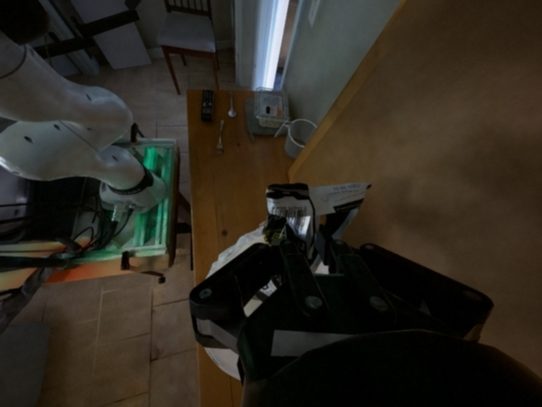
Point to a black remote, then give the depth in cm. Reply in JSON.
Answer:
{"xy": [209, 116], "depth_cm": 74.7}

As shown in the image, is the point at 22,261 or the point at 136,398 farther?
the point at 136,398

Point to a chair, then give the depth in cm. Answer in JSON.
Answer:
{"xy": [205, 46], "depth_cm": 149.8}

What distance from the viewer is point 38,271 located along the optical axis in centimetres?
56.2

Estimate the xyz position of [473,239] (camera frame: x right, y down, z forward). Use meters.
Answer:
(0.248, 0.044, 0.217)

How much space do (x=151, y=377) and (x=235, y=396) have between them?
1.065 m

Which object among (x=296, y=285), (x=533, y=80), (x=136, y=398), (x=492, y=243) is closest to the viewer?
(x=296, y=285)

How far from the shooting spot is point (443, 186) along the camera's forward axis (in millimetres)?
240

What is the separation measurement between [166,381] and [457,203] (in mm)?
1680

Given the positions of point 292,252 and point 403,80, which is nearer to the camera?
point 292,252

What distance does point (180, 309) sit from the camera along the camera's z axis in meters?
1.243

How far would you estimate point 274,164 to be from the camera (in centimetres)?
75.0

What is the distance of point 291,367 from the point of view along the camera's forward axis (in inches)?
1.47

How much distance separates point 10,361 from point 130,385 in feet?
1.929

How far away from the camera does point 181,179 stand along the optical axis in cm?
156.3

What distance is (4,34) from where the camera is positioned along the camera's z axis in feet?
0.495

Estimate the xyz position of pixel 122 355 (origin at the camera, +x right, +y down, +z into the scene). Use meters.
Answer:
(-0.940, 0.958, 1.116)

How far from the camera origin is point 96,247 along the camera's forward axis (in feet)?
2.023

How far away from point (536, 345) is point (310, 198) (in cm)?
28.1
